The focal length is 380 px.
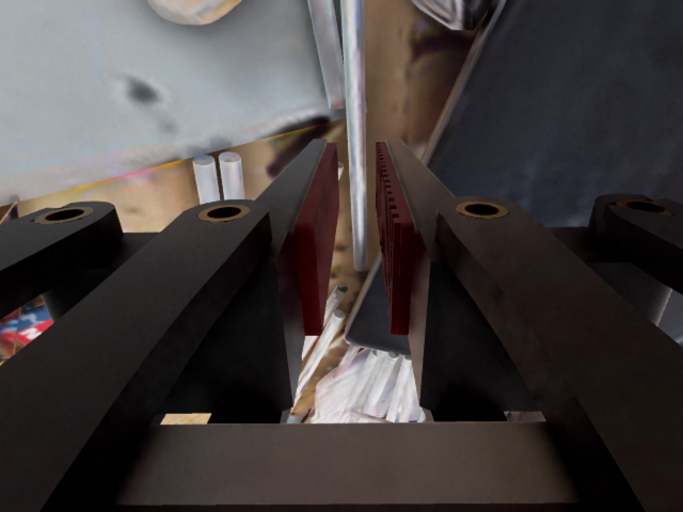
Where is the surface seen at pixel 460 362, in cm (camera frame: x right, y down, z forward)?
(1.6, 1.4, 5.0)

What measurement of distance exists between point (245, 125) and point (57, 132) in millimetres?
60

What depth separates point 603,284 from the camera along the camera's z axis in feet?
0.098

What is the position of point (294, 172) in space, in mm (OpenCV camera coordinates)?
(-10, -18, 83)

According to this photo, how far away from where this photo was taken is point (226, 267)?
3.6 centimetres

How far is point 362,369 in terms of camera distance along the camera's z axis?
0.853 feet

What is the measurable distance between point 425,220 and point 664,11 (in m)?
0.097

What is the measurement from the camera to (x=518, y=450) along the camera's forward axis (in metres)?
0.022

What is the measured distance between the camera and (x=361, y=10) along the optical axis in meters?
0.112

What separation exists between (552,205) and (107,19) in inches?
6.17

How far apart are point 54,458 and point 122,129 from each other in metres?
0.140

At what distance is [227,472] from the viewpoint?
2.2 centimetres

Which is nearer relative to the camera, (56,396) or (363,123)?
(56,396)

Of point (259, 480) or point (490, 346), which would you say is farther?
point (490, 346)

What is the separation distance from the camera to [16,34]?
0.363 ft

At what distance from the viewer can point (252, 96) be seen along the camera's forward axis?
135 millimetres

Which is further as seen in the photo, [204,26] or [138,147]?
[138,147]

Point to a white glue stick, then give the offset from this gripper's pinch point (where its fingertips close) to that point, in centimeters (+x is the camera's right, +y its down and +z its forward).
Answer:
[356, 41], offset (0.0, -4.1, -0.5)
